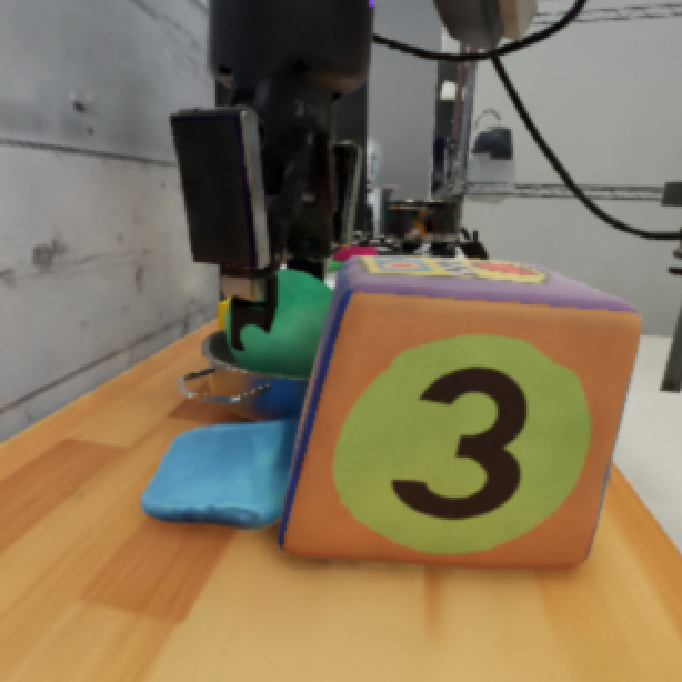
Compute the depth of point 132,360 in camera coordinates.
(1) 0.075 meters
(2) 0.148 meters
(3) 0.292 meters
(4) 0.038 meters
3
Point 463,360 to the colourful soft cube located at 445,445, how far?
0.024 meters
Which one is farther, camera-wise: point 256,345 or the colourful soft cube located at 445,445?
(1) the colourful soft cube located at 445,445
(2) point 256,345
2
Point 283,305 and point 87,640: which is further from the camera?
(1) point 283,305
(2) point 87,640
1
